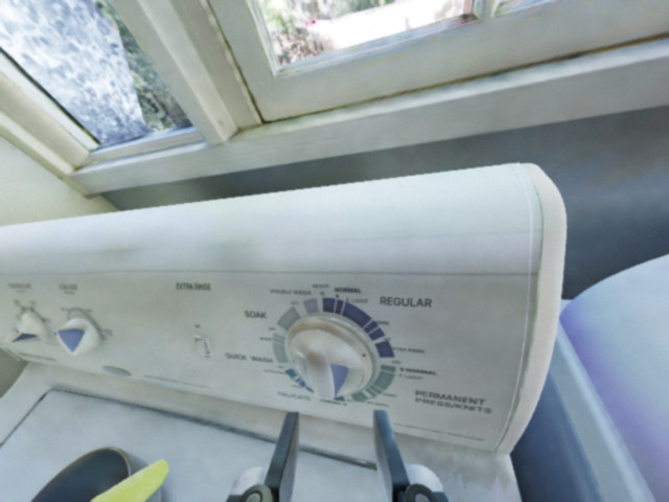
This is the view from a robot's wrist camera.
Question: Point (387, 442) is less than 0.19 metres from camera, true?
Answer: yes

Question: Point (272, 489) is less than 0.19 metres from camera, true?
Answer: yes

Question: The small washer knob at (77, 345) is less than 0.1 metres from camera, true?
Answer: no

Question: Point (289, 359) is less than 0.4 metres from camera, true?
Answer: yes

Question: Point (69, 332) is less than 0.5 metres from camera, true?
Answer: yes

Question: Point (41, 321) is less than 0.2 metres from camera, true?
Answer: no

Question: Find the depth of point (568, 131). In meters, please. Answer in a sentence.
Answer: I'd say 0.253 metres.

Question: What is the distance between the camera and point (623, 203) (meters)? Answer in a sentence.
Answer: I'd say 0.311 metres.

